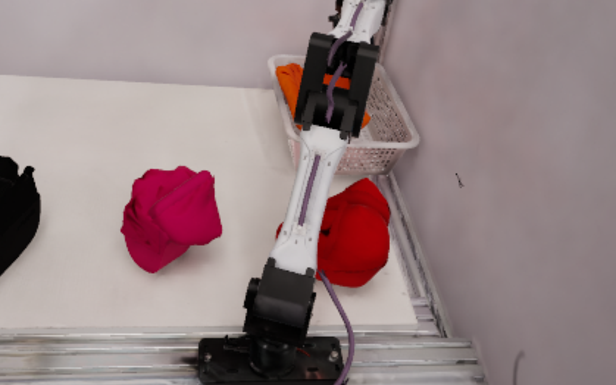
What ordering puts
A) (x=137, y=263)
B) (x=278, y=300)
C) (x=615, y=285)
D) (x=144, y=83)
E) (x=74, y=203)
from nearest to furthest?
(x=615, y=285), (x=278, y=300), (x=137, y=263), (x=74, y=203), (x=144, y=83)

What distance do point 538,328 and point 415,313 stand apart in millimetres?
251

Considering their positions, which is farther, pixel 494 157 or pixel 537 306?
pixel 494 157

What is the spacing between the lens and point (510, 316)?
2.718ft

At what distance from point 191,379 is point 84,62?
85.7 centimetres

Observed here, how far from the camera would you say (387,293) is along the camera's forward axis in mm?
991

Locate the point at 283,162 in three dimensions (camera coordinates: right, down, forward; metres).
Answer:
(-0.051, -0.062, 1.230)

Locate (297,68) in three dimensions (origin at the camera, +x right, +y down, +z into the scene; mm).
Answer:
(-23, -272, 1320)

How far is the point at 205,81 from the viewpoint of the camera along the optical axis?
1435 millimetres

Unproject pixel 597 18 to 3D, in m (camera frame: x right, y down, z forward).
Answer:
(0.315, -0.190, 0.661)

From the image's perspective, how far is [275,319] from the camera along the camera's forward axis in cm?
76.9

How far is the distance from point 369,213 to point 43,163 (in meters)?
0.631

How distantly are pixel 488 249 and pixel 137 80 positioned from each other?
914mm

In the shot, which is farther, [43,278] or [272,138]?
[272,138]

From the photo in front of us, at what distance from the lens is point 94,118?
4.138 feet

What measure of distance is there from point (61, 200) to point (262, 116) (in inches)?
18.99

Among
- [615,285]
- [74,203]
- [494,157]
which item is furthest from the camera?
[74,203]

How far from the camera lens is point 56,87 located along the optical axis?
1.333m

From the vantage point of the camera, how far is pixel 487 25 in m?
0.913

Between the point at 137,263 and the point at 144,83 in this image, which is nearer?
the point at 137,263

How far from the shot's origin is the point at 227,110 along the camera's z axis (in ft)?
4.434

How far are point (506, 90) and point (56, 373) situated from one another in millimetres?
726

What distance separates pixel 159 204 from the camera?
866mm
